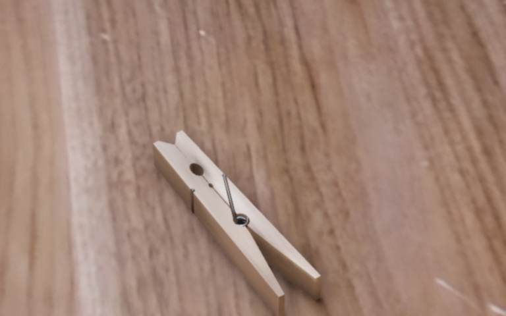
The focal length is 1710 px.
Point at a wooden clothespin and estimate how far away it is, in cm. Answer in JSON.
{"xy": [249, 225], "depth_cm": 49.5}
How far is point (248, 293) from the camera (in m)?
0.49
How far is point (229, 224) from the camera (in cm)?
49.6
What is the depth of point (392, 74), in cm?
55.3
